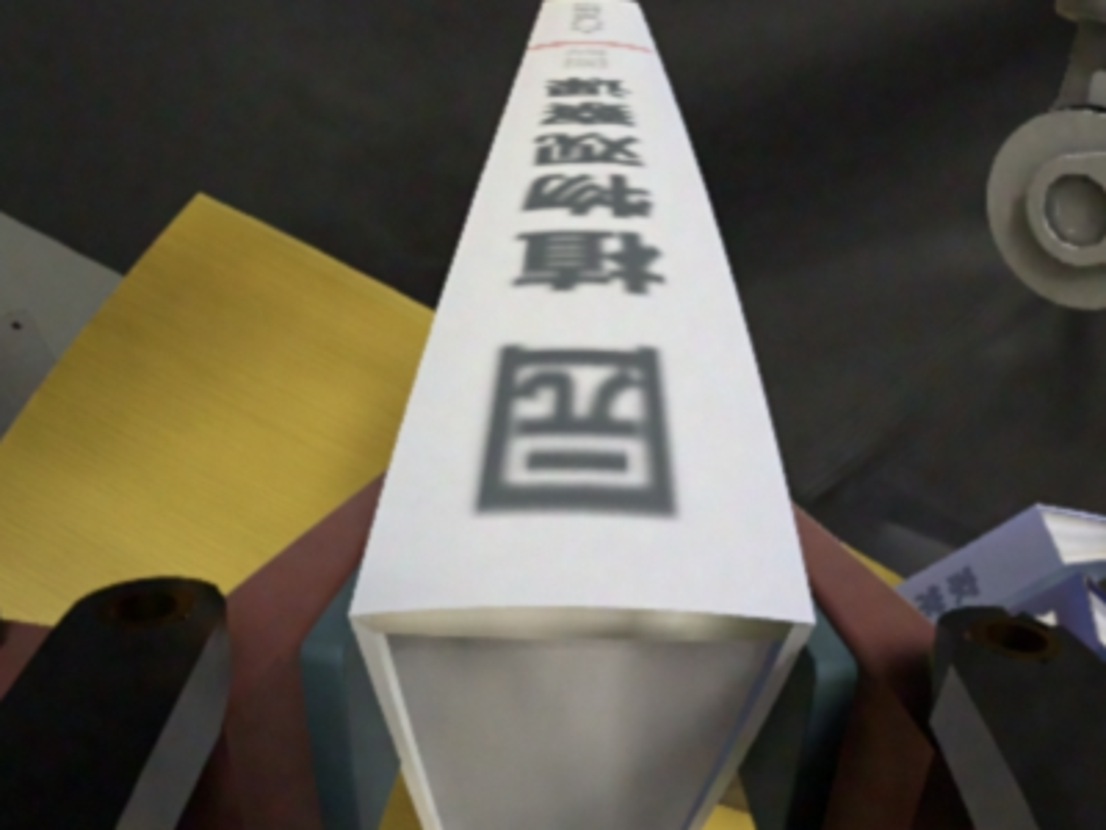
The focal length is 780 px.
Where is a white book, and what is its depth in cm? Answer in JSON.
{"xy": [629, 684], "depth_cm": 6.0}
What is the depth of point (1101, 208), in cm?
18.9
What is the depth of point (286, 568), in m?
0.06
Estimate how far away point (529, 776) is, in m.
0.07
